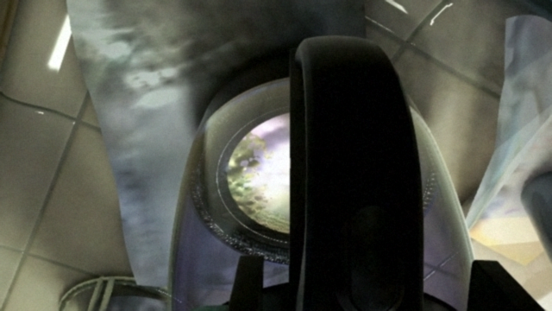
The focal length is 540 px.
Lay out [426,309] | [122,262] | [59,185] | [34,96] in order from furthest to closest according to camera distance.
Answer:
[122,262], [59,185], [34,96], [426,309]

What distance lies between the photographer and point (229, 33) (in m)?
0.31

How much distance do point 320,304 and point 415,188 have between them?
0.138 feet

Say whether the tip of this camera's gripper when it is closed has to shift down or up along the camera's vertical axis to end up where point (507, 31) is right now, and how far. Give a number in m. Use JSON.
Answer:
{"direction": "up", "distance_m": 0.091}

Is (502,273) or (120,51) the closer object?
(502,273)

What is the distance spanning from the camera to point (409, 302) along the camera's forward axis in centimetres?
15.0

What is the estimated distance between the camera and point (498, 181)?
13.24 inches

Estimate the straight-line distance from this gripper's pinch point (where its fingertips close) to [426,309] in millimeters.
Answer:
47

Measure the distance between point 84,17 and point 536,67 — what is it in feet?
0.78

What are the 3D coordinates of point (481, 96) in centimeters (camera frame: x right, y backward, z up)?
(13.2, -34.3, 3.8)

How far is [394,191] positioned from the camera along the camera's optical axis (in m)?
0.15

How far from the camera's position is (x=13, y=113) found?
0.35 metres

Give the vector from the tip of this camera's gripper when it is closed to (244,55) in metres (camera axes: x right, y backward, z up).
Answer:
(-0.046, -0.159, 0.099)

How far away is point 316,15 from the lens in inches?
11.72

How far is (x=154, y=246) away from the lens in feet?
1.41

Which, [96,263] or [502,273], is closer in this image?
[502,273]

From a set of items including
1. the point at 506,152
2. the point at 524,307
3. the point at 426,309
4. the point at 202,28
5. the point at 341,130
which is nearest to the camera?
the point at 524,307

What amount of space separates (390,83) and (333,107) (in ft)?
0.07

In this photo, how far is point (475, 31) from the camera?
0.31 m

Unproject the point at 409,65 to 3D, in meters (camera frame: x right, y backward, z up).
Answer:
(0.082, -0.329, 0.055)

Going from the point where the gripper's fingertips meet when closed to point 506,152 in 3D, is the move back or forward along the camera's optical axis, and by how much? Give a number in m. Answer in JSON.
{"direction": "forward", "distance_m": 0.123}

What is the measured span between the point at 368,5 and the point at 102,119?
184mm

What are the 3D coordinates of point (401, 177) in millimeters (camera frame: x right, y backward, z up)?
(35, -151, -6)

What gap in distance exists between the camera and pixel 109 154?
372 millimetres

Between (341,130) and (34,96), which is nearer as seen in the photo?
(341,130)

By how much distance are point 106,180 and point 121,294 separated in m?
0.14

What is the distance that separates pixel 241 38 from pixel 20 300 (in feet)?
1.10
